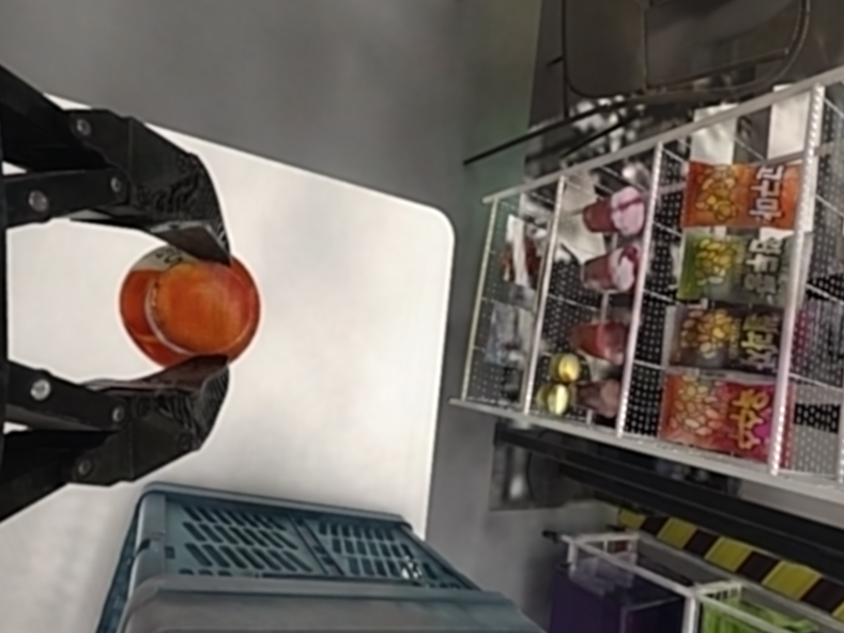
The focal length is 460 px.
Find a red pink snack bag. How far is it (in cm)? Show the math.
Pixel: (747, 417)
Endpoints: (712, 448), (720, 379)
Apparent size = √((720 - 712)² + (448 - 379)²) = 69 px
True size ≈ 15.0 cm
Depth = focal length × true size / apparent size = 460 × 15.0 / 69 = 100.0 cm
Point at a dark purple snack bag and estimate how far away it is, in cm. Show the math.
Pixel: (753, 334)
Endpoints: (722, 369), (729, 309)
Apparent size = √((729 - 722)² + (369 - 309)²) = 60 px
True size ≈ 13.4 cm
Depth = focal length × true size / apparent size = 460 × 13.4 / 60 = 102.7 cm
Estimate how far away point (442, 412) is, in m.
1.514
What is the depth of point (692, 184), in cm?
107.1
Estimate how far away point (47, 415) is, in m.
0.098
